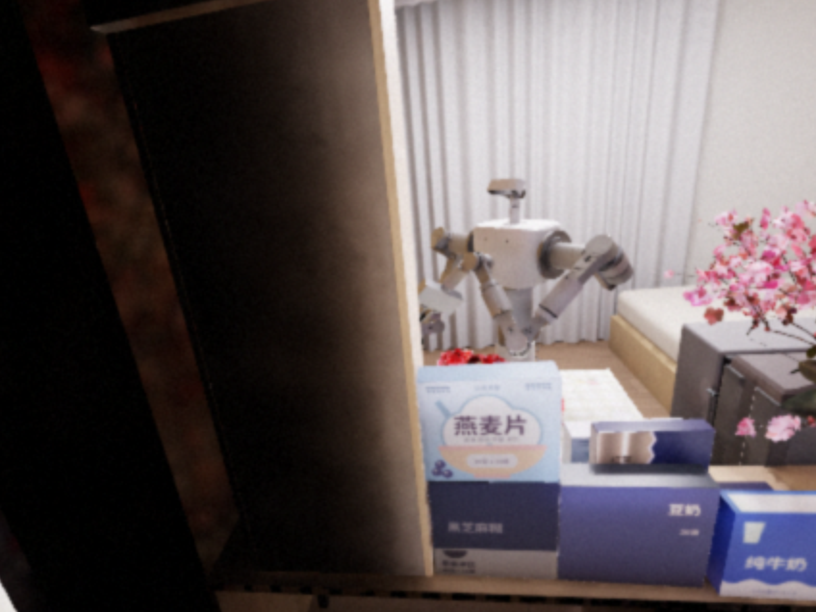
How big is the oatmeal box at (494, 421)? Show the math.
Actual span ≈ 26.6 cm
Edge pixels: (419, 421), (560, 421)
Span in pixels = 560 - 419 = 141 px
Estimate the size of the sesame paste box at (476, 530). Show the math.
Actual span ≈ 26.4 cm
Edge pixels: (431, 530), (557, 530)
Span in pixels = 557 - 431 = 126 px
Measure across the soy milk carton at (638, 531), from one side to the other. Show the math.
Actual span ≈ 26.7 cm
Edge pixels: (637, 585), (640, 463)
Span in pixels = sqrt((640 - 637)^2 + (585 - 463)^2) = 122 px
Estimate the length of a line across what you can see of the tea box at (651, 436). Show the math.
Actual span ≈ 9.2 cm
Edge pixels: (650, 463), (653, 419)
Span in pixels = sqrt((653 - 650)^2 + (463 - 419)^2) = 44 px
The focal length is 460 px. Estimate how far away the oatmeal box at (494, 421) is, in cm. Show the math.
Distance = focal length * actual span / span in pixels = 460 * 26.6 / 141 = 86.8 cm
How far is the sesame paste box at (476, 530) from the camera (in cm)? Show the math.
Distance = focal length * actual span / span in pixels = 460 * 26.4 / 126 = 96.4 cm
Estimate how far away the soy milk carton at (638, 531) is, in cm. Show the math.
Distance = focal length * actual span / span in pixels = 460 * 26.7 / 122 = 100.7 cm
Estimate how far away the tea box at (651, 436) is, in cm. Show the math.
Distance = focal length * actual span / span in pixels = 460 * 9.2 / 44 = 96.2 cm
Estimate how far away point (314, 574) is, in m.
1.10
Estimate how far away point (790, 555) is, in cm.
86.4
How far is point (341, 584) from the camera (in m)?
1.07
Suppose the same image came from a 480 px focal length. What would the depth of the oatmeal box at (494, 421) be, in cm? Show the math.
Distance = focal length * actual span / span in pixels = 480 * 26.6 / 141 = 90.6 cm
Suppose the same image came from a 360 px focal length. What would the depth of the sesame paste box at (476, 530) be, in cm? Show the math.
Distance = focal length * actual span / span in pixels = 360 * 26.4 / 126 = 75.4 cm
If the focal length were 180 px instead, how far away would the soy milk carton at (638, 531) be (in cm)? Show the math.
Distance = focal length * actual span / span in pixels = 180 * 26.7 / 122 = 39.4 cm
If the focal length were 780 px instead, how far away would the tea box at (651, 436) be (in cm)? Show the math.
Distance = focal length * actual span / span in pixels = 780 * 9.2 / 44 = 163.1 cm
